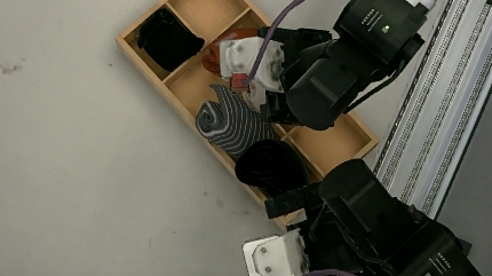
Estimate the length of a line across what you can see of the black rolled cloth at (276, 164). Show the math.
True size ≈ 8.2 cm
Endpoints: (238, 179), (299, 156)
Size in pixels = sqrt((299 - 238)^2 + (179 - 156)^2) = 65 px
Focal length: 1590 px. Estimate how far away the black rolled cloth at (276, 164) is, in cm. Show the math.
Distance = focal length * true size / size in pixels = 1590 * 8.2 / 65 = 200.6 cm
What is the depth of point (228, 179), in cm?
197.3
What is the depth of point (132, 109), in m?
1.99
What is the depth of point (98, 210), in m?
1.96
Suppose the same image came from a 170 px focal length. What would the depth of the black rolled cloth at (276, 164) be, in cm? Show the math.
Distance = focal length * true size / size in pixels = 170 * 8.2 / 65 = 21.4 cm
